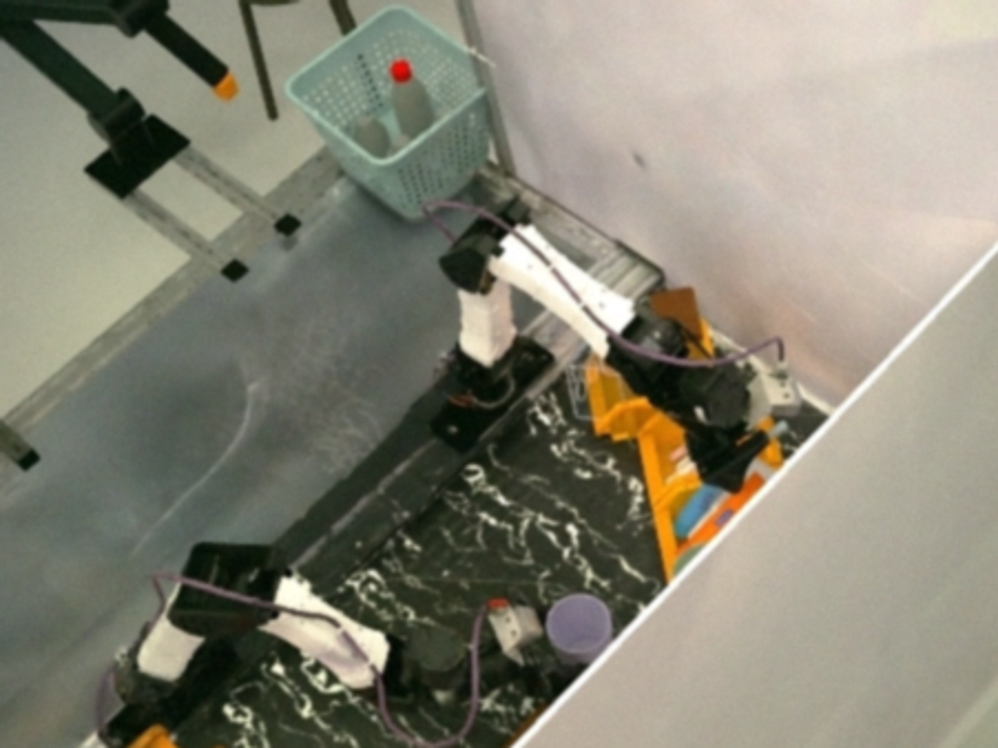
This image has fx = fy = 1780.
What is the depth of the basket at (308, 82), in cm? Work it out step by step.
Actual size ≈ 28.2 cm
Edges: (346, 35), (461, 179)
Size in the image = √((461 - 346)² + (179 - 35)²) = 184 px
Distance from the camera = focal length · actual size / size in the image = 1780 · 28.2 / 184 = 272.8 cm
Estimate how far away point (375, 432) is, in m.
2.526
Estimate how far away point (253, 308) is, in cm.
268.4
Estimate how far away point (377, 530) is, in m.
2.441
